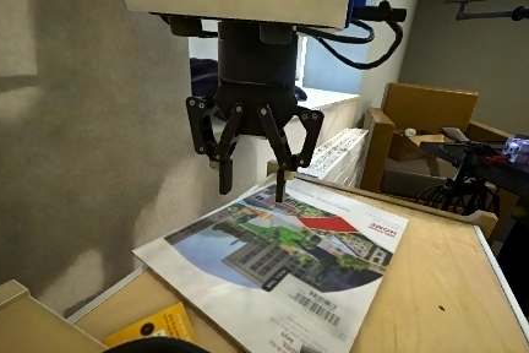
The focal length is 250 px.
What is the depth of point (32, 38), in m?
0.209
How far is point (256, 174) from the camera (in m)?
0.615
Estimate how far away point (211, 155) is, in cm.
27.0
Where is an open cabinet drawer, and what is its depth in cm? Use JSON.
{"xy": [448, 269], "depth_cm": 28.5}
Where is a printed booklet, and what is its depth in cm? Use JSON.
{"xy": [301, 278], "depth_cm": 24.4}
